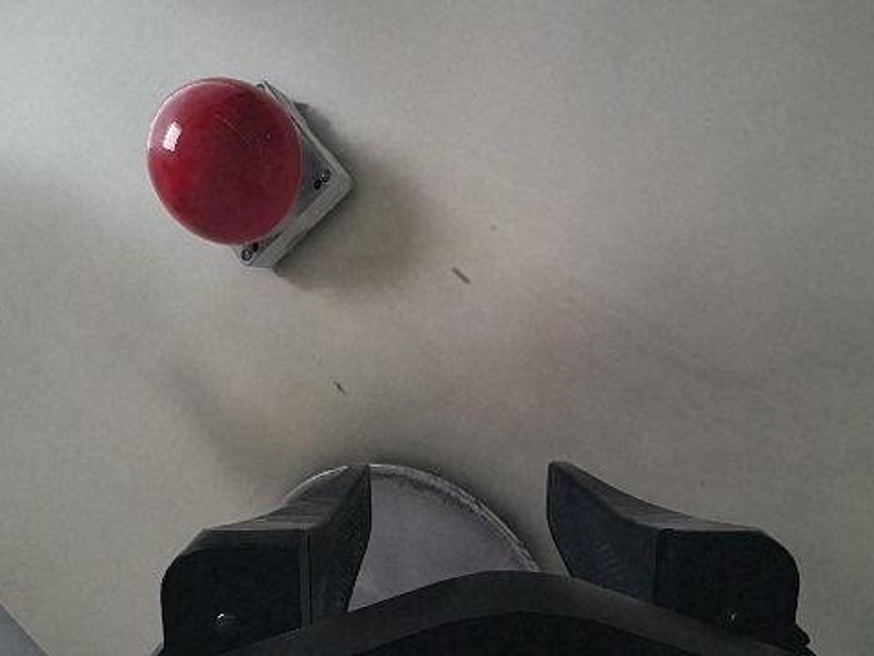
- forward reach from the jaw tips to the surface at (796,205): 6.5 centimetres
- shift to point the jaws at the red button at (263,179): left: 9.4 centimetres, then up: 12.3 centimetres
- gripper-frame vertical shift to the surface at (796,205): up: 10.7 centimetres
